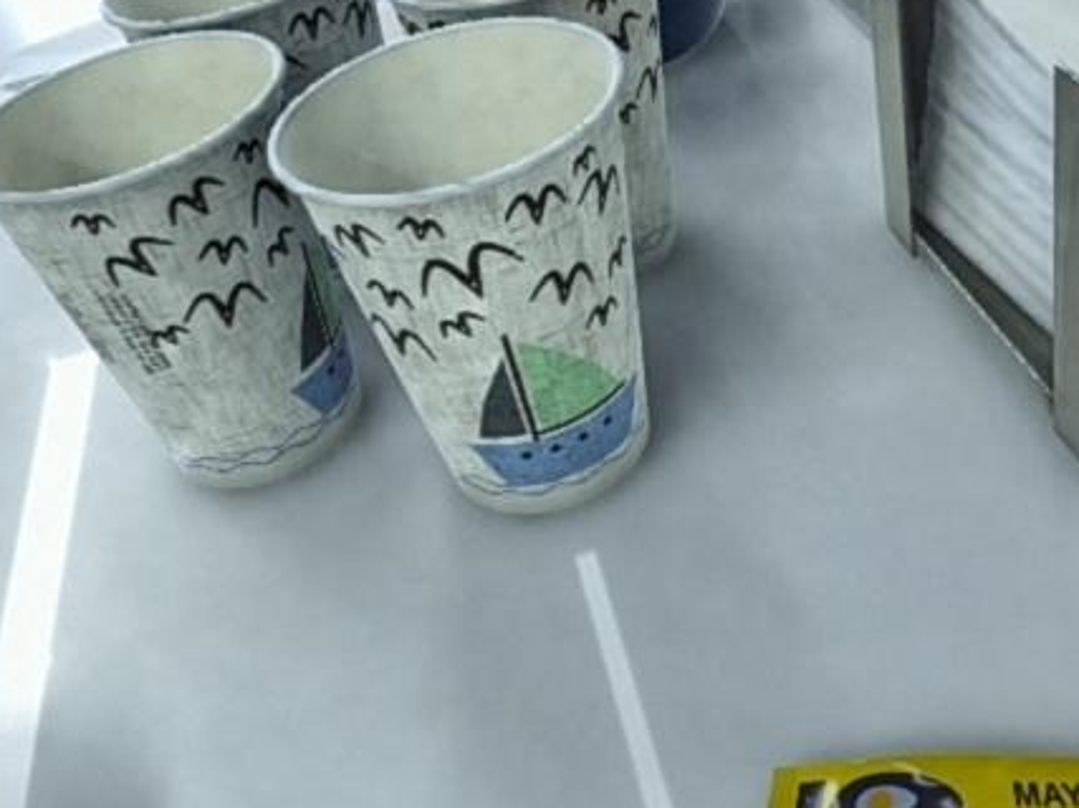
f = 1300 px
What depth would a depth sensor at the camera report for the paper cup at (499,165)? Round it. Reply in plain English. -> 14 inches, roughly.
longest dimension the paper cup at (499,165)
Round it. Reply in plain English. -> Around 5 inches, longest side.
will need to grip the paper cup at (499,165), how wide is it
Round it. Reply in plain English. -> Around 3 inches, I'd say.
